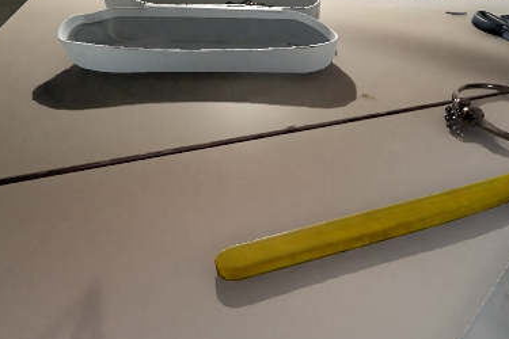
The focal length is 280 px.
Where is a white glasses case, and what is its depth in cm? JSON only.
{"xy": [221, 40], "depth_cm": 20.2}
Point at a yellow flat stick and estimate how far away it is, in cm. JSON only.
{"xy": [274, 255], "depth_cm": 7.9}
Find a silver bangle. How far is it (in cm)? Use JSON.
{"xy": [460, 114], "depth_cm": 13.4}
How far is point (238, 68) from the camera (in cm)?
16.6
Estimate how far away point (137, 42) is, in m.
0.193
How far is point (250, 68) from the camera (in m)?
0.167
